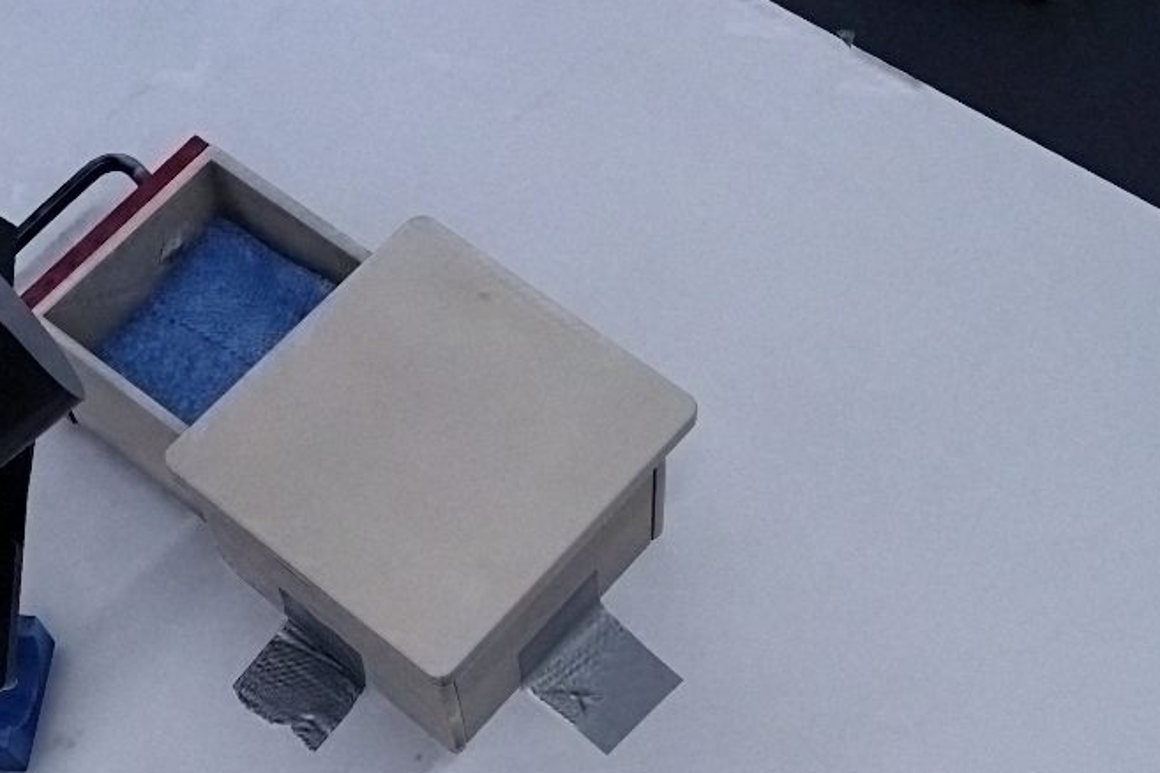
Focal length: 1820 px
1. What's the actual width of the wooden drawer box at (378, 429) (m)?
0.153
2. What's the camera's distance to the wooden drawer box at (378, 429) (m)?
0.697
